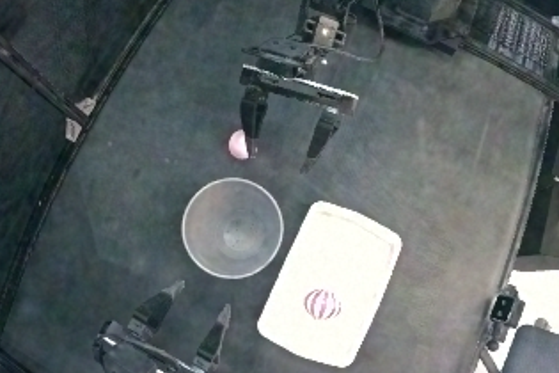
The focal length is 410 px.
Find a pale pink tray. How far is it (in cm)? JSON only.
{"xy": [345, 254], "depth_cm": 59.2}
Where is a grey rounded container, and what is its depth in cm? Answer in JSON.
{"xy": [251, 253], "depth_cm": 57.5}
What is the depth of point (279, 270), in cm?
57.9
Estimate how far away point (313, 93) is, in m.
0.654
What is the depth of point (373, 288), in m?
0.585
